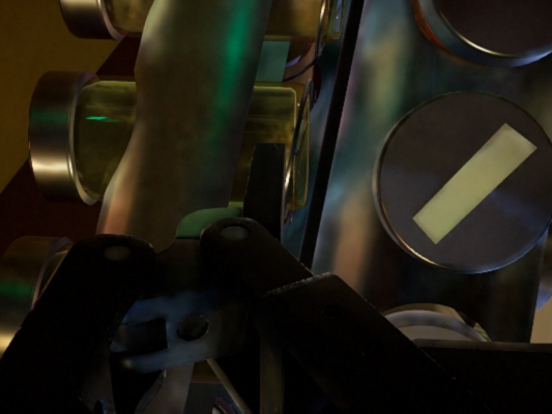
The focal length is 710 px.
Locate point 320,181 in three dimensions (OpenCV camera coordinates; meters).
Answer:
(0.016, -0.009, 0.259)

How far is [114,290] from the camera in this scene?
103 mm

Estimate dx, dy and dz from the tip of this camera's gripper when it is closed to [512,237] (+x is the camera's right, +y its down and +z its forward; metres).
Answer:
(0.022, 0.016, 0.003)

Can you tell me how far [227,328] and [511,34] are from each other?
0.108 metres

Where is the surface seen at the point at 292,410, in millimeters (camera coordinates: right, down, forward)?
(2, 29, 102)

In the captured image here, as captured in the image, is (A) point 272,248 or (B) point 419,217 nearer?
(A) point 272,248

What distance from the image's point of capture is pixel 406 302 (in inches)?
7.49

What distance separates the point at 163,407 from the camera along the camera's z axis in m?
0.187

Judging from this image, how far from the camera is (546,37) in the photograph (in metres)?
0.174

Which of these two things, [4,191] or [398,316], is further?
[4,191]

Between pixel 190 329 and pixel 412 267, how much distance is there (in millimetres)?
88

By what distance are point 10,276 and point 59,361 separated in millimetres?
128

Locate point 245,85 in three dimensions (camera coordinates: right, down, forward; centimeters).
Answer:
(-0.8, -3.4, 19.6)

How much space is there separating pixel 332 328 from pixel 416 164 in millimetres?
90

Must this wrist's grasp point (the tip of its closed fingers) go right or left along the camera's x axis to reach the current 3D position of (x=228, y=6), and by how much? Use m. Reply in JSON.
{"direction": "left", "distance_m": 0.048}

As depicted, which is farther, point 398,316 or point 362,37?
point 362,37

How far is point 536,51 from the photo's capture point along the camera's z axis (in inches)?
6.87

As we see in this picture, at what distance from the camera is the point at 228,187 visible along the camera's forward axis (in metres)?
0.193

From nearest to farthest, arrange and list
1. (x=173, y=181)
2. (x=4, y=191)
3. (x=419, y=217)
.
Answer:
1. (x=419, y=217)
2. (x=173, y=181)
3. (x=4, y=191)

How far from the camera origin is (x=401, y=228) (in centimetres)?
17.2

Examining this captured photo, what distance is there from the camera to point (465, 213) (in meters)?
0.170

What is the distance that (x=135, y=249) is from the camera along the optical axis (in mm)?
112

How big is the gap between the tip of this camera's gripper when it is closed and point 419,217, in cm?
1.2

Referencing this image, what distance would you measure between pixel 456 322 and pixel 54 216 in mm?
303

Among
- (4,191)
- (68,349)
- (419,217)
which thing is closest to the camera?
(68,349)

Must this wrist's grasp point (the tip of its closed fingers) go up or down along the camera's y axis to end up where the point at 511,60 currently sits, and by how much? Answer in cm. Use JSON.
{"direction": "up", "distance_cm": 2.8}

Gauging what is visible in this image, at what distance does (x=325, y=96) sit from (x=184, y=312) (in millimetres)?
225
